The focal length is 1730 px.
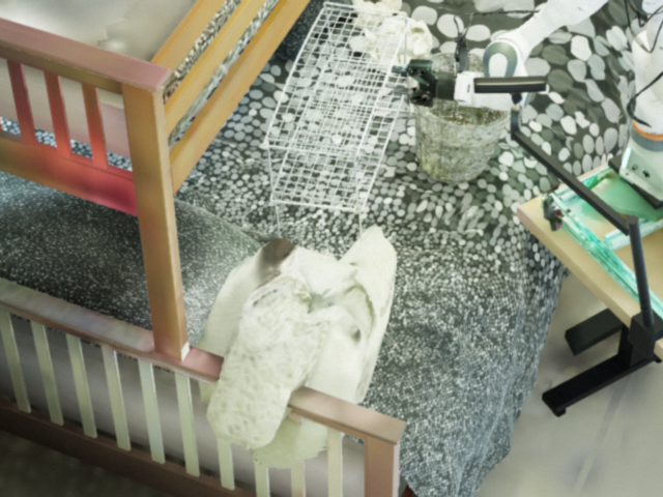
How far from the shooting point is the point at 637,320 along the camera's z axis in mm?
4346

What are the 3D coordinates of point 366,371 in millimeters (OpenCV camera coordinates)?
(84, 296, 4182)

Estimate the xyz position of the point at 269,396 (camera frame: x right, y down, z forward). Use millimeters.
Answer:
(-141, 338, 3969)

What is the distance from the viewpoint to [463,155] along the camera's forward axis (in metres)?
4.56

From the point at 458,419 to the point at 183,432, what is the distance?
686 millimetres

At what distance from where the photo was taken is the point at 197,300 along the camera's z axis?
4279mm

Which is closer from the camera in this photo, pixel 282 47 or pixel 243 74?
pixel 243 74

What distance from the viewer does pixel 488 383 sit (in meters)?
4.48

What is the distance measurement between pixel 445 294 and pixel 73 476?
127.7 centimetres

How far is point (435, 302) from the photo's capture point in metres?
4.42

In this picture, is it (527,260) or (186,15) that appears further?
(527,260)

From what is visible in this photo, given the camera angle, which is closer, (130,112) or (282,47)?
(130,112)

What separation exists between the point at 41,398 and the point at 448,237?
115.6 centimetres

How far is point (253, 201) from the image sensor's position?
4649mm

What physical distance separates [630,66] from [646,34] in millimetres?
954

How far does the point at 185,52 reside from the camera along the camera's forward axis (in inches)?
141.37

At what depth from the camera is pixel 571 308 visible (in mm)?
5405
